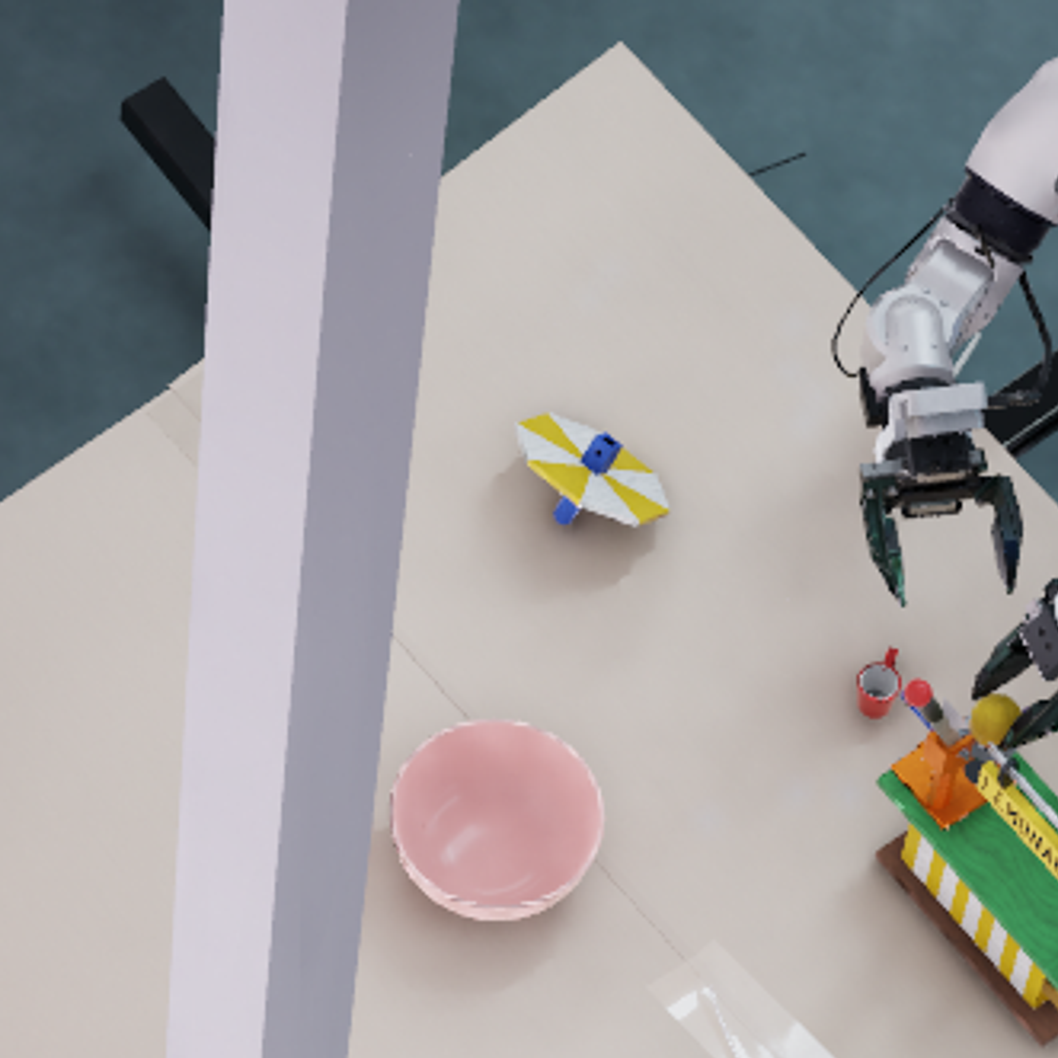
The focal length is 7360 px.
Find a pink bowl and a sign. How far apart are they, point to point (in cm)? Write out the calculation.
Pink bowl: at (474, 797), depth: about 455.3 cm
Sign: at (1040, 842), depth: about 440.5 cm
Difference across the image: about 35.0 cm
Depth difference = 455.3 - 440.5 = 14.8 cm
Total distance = sqrt(difference across the image^2 + depth difference^2) = sqrt(35.0^2 + 14.8^2) = 38.0 cm
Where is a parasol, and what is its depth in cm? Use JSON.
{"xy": [612, 468], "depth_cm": 465.5}
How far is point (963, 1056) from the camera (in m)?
4.521
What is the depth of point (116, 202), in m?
5.640
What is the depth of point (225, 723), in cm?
299.0
